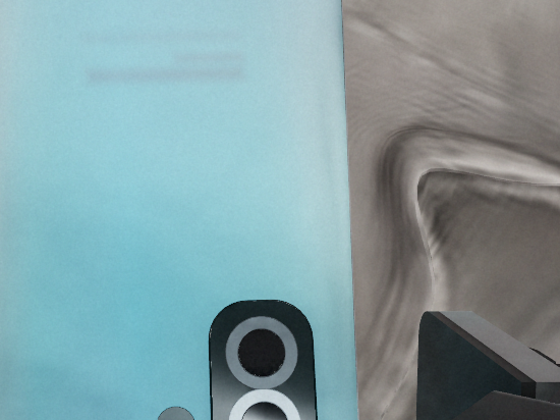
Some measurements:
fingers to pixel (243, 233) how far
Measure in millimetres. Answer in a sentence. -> Measured at the fingertips, my distance to pixel (243, 233) is 30 mm.
